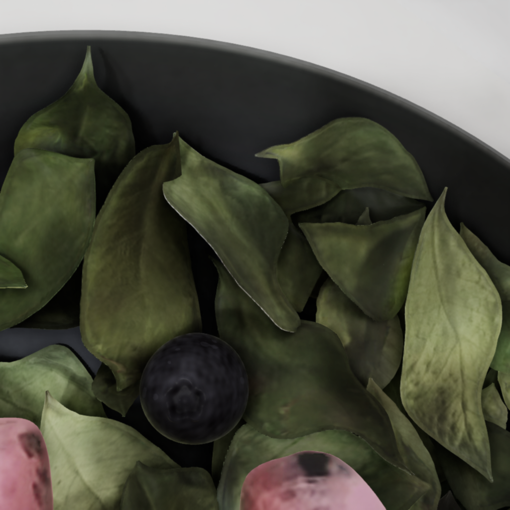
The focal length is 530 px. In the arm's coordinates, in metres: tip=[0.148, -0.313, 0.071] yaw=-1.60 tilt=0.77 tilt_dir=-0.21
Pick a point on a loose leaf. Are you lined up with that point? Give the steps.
Loose leaf: pixel (451, 321)
Where the gripper would land if it went straight down: (143, 394)
Error right in the image ≈ 0.055 m
Error up in the image ≈ 0.021 m
Image right, in the arm's axes = (cos(yaw), sin(yaw)) = (cos(-1.60), sin(-1.60)) = (-0.029, -1.000)
Image up, in the arm's axes = (-sin(yaw), cos(yaw)) = (1.000, -0.029)
Move = error right × image right + error up × image up = 0.055 × (-0.029, -1.000) + 0.021 × (1.000, -0.029) = (0.019, -0.056) m
Target = tip + move = (0.148, -0.313) + (0.019, -0.056) = (0.167, -0.369) m
Length of the move = √(0.019² + (-0.056)²) = 0.059 m
Lined up (within 0.02 m)? 0.059 ≥ 0.02, so no
